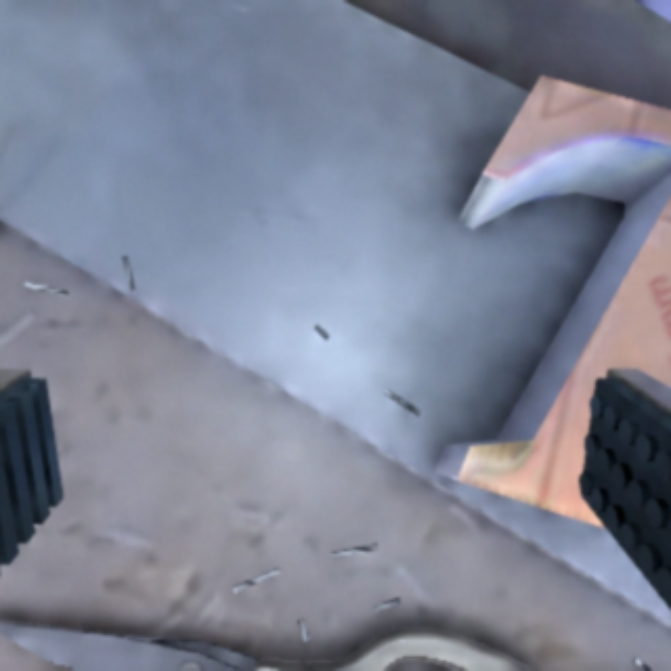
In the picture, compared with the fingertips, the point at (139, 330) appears higher.
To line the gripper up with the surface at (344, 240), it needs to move 0.3 in to the right.
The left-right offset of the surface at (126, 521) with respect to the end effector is 2.6 in to the left.
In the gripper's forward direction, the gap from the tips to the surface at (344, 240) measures 4.4 in.
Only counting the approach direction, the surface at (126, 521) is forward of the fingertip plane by 2.9 in.
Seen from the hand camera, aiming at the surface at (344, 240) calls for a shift up.
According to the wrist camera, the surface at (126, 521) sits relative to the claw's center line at 2.9 in down.
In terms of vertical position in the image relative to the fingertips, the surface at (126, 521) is further down.
